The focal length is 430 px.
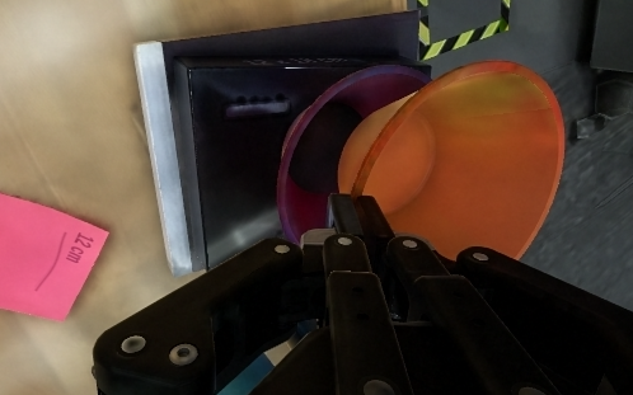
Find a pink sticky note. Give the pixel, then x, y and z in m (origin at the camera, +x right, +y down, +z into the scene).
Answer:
(51,243), at (-0.167, 0.029, 0.261)

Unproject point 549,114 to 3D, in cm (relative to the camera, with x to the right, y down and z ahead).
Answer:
(10.3, -3.7, 19.9)

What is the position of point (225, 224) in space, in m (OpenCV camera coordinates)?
(-0.057, 0.017, 0.268)

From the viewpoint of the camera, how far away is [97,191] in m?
0.266

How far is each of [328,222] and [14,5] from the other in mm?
201

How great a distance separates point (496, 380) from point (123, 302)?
0.946ft

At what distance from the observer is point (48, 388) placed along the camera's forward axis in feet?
0.983

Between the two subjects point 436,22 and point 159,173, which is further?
point 436,22

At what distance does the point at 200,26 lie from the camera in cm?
26.1

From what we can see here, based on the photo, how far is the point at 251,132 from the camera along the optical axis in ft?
0.829

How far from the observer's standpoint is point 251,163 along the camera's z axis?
260mm

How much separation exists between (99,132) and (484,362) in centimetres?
24.9

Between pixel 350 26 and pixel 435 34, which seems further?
pixel 435 34

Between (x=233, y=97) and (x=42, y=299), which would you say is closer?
(x=233, y=97)

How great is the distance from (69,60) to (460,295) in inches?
9.43

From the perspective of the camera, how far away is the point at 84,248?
271 millimetres

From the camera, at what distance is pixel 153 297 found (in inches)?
12.38

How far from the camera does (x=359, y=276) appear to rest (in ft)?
0.328
